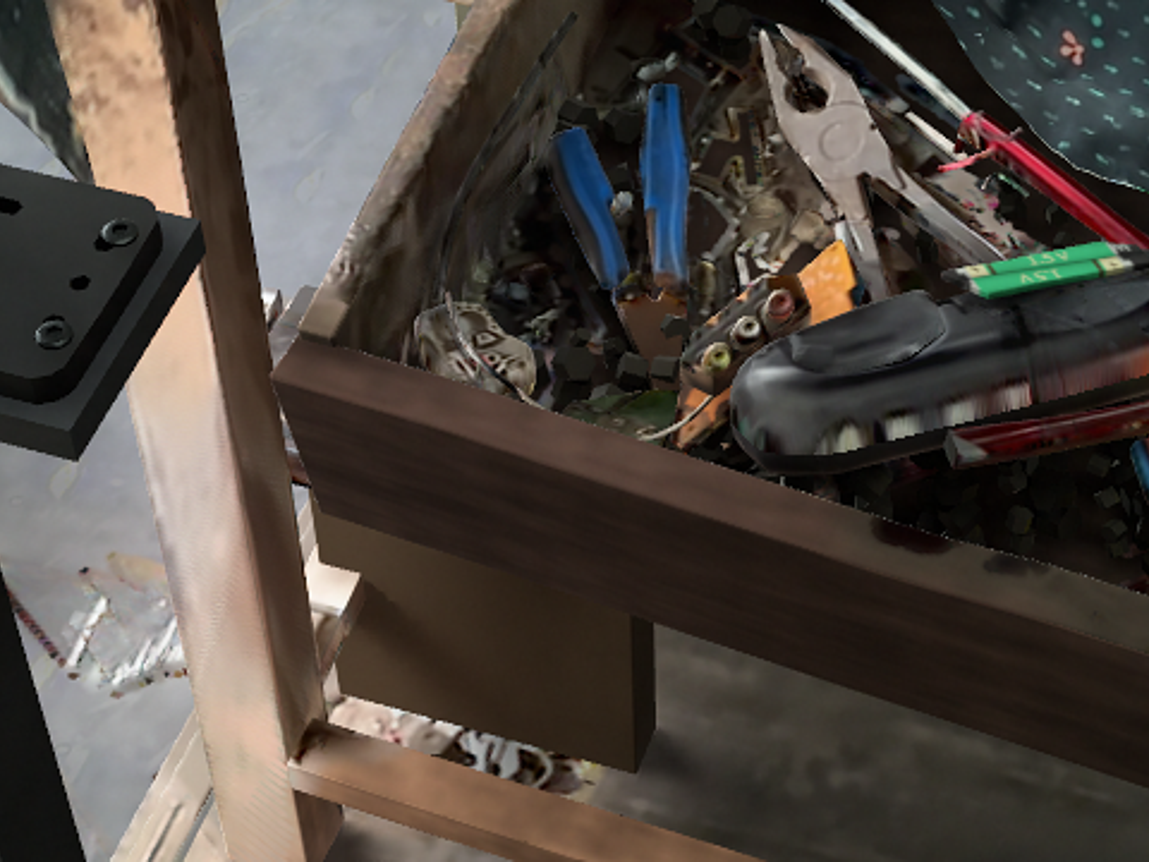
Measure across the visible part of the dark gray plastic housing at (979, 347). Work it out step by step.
Physical size ≈ 5.2 cm
Edges: (959, 268), (998, 423)
Size in the image = √((998 - 959)² + (423 - 268)²) = 160 px
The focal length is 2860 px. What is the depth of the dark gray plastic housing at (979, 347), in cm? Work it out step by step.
Depth = focal length · physical size / size in the image = 2860 · 5.2 / 160 = 93.0 cm
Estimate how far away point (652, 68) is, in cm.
106.6
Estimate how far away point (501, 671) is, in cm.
173.6
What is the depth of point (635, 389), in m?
0.981
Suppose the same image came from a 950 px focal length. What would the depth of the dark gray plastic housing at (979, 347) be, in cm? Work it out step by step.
Depth = focal length · physical size / size in the image = 950 · 5.2 / 160 = 30.9 cm
